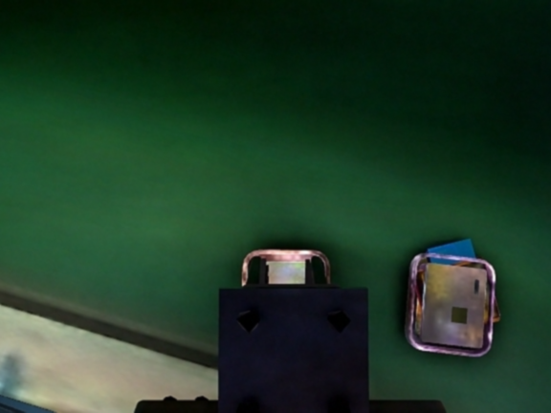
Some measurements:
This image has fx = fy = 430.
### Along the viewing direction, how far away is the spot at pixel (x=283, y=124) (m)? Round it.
about 0.22 metres

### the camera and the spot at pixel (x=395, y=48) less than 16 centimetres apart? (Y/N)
N

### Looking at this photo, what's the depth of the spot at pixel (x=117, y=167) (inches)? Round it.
about 9 inches

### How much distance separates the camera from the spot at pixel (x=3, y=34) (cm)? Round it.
about 23 centimetres

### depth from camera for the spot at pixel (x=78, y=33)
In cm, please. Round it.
about 23 centimetres

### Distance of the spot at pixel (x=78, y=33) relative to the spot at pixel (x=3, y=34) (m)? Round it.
about 0.04 metres

